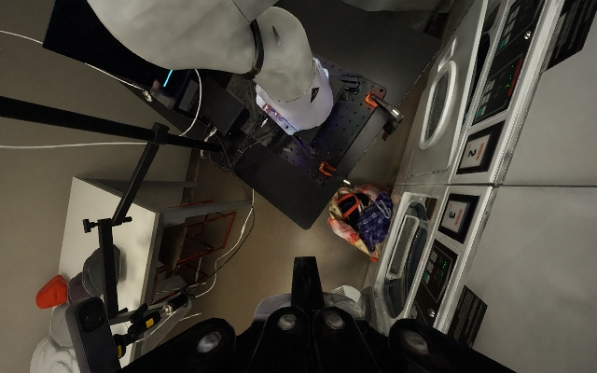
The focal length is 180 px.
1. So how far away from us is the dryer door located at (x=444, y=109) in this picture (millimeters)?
678 mm
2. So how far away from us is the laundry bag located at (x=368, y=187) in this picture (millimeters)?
1382 mm
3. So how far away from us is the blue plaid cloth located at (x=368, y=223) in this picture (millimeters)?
1171 mm
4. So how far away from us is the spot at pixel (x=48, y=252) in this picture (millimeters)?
1159 mm
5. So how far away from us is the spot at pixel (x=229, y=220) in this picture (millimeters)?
1916 mm
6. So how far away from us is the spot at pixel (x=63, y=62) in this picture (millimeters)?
1023 mm
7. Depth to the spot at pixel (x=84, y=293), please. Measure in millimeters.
1016 mm
